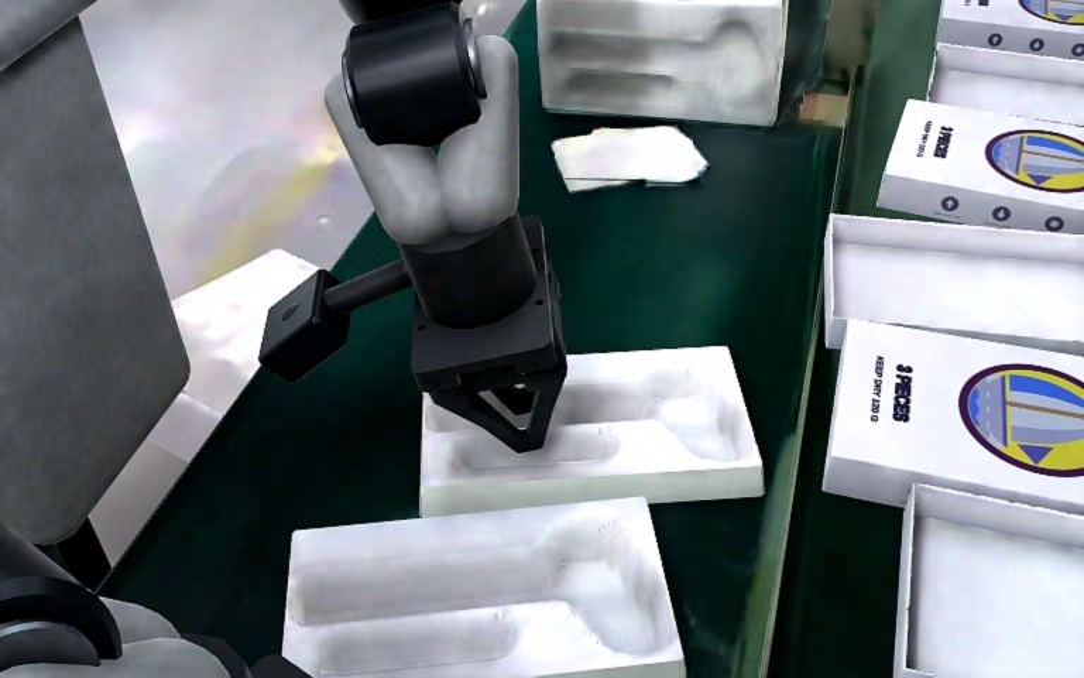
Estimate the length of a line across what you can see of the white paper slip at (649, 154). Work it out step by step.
Physical size ≈ 8.9 cm
Edge pixels: (578, 153), (695, 156)
Apparent size = √((695 - 578)² + (156 - 153)²) = 117 px
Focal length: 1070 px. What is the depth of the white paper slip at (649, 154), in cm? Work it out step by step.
Distance = focal length × physical size / apparent size = 1070 × 8.9 / 117 = 81.4 cm
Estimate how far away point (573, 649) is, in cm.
47.3
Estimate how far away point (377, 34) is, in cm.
44.8
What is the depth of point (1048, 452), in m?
0.527
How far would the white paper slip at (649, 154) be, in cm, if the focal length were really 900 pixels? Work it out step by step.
Distance = focal length × physical size / apparent size = 900 × 8.9 / 117 = 68.5 cm
